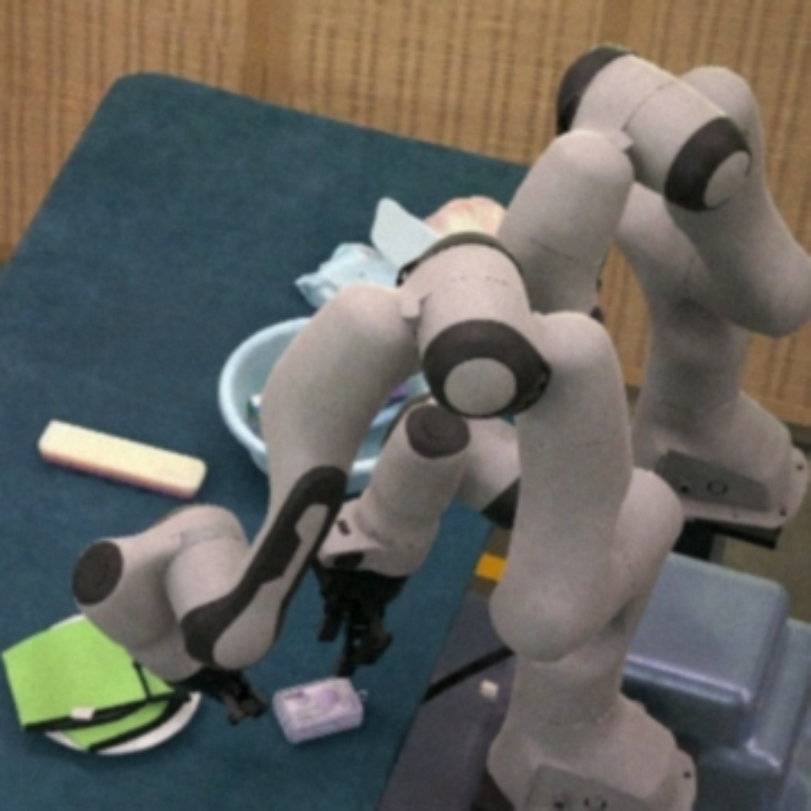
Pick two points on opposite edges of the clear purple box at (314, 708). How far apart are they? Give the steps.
Actual size ≈ 9.1 cm
Endpoints: (278, 718), (357, 698)
Apparent size = √((357 − 278)² + (718 − 698)²) = 81 px
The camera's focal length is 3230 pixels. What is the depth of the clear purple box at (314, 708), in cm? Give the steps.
Depth = focal length × actual size / apparent size = 3230 × 9.1 / 81 = 362.9 cm
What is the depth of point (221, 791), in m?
3.500
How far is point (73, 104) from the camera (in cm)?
490.9
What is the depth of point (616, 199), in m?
3.254
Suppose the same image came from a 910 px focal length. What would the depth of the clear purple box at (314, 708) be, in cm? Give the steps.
Depth = focal length × actual size / apparent size = 910 × 9.1 / 81 = 102.2 cm
